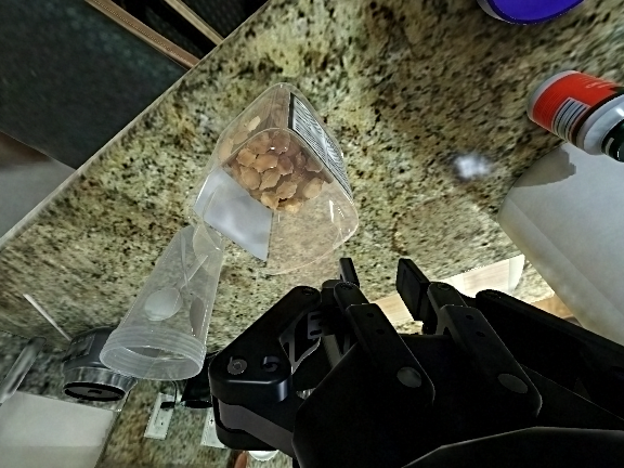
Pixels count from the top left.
the point at (334, 441) depth estimate	6 cm.
further back: the long grey utensil at (24, 365) or the bottle at (574, 109)	The long grey utensil.
measured depth of the point at (100, 134)	61 cm.
nearer the camera, the point at (333, 73) or the clear container at (275, 134)	The clear container at (275, 134).
front-most of the point at (380, 286), the point at (346, 410)	The point at (346, 410).
sensor-to-point at (443, 393) distance	7 cm.
distance camera to the point at (133, 25)	53 cm.
